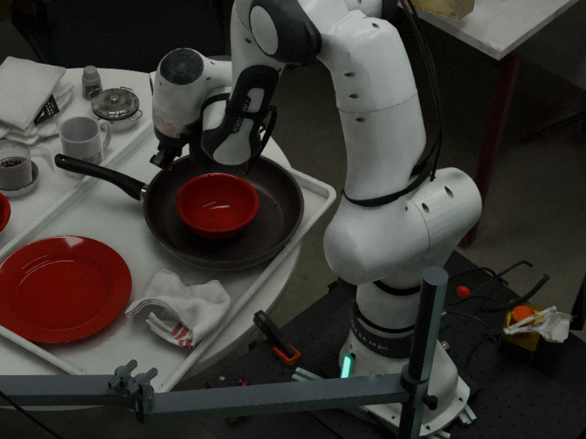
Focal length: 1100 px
From the camera, how far is the folded cloths at pixel 22,90? Answer: 233 cm
The white towel at pixel 182,319: less than 400 cm from camera? (yes/no) Answer: yes
Estimate how far from the lens the red plate at pixel 87,287 is. Answer: 205 cm
Any idea how far the folded cloths at pixel 22,90 is from point 504,316? Answer: 111 cm
